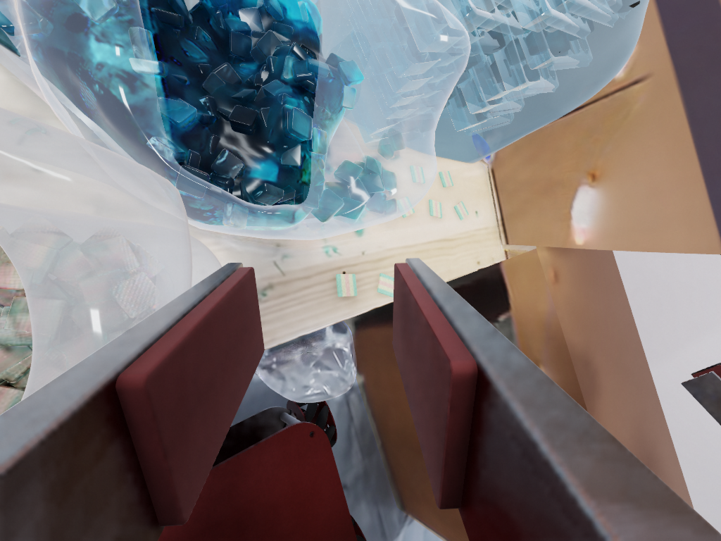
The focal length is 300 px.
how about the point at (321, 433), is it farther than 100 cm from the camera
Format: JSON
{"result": false}
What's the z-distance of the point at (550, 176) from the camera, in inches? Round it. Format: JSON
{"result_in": 16}
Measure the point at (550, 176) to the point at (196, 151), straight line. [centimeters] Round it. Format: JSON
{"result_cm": 43}
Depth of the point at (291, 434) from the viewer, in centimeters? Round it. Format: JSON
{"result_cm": 62}
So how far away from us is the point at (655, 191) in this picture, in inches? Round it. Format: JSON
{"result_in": 14}
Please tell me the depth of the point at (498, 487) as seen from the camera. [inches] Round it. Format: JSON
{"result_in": 1}
